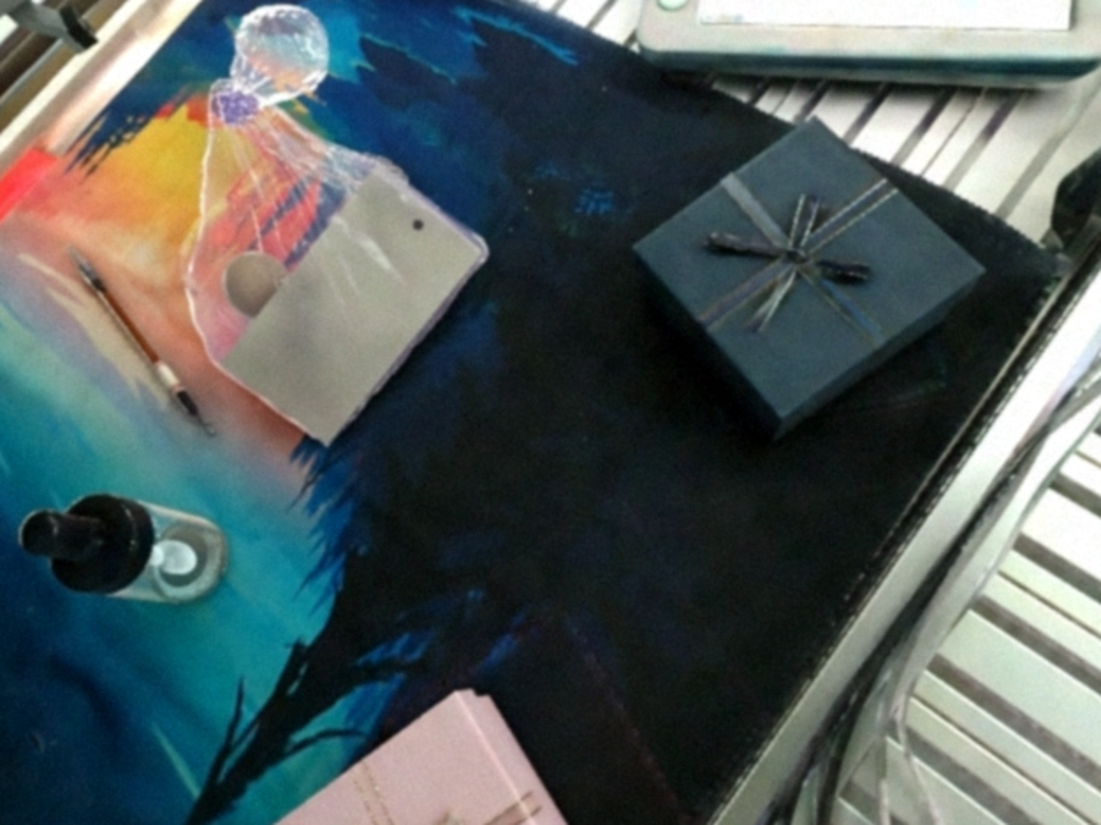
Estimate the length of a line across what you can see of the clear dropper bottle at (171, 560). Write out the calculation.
Real size ~ 6.3 cm
Edges: (160, 601), (184, 514)
Size in the image = sqrt((184 - 160)**2 + (601 - 514)**2) = 90 px
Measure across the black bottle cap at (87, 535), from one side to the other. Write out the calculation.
Real size ~ 6.3 cm
Edges: (87, 496), (87, 592)
Size in the image = 592 - 496 = 96 px
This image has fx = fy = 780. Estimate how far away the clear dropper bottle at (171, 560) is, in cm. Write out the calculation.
Distance = focal length * real size / size in the image = 780 * 6.3 / 90 = 54.6 cm
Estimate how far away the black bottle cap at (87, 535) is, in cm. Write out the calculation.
Distance = focal length * real size / size in the image = 780 * 6.3 / 96 = 51.2 cm
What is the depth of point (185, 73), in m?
0.764
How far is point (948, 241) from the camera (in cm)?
47.3
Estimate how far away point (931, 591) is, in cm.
41.8
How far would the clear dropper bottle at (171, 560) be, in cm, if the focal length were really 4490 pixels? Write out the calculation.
Distance = focal length * real size / size in the image = 4490 * 6.3 / 90 = 314.3 cm
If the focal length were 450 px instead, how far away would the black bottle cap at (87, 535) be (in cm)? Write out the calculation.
Distance = focal length * real size / size in the image = 450 * 6.3 / 96 = 29.5 cm
